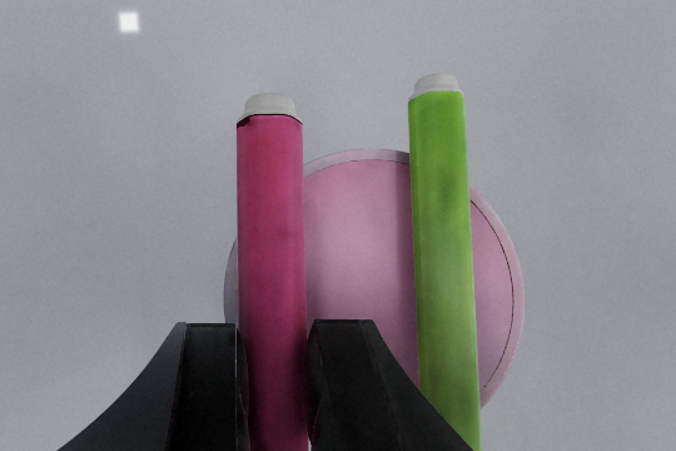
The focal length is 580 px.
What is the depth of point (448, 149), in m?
0.14
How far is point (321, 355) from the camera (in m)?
0.11
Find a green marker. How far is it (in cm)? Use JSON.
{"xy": [442, 310], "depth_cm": 13.7}
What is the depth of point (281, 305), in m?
0.12
